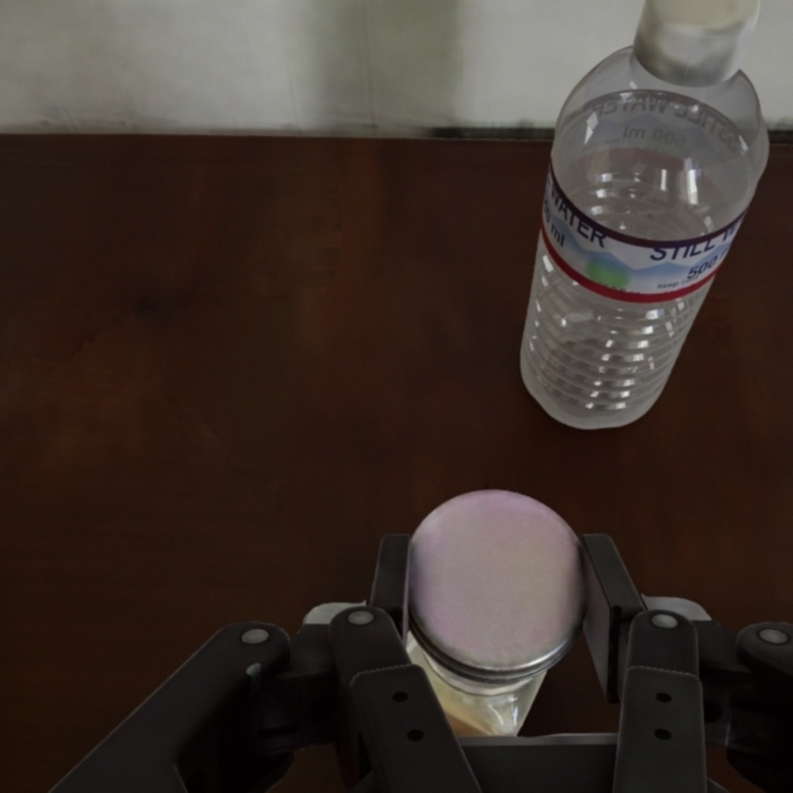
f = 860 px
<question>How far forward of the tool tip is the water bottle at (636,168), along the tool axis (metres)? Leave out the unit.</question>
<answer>0.065</answer>
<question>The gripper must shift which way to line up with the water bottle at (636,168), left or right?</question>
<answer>right</answer>
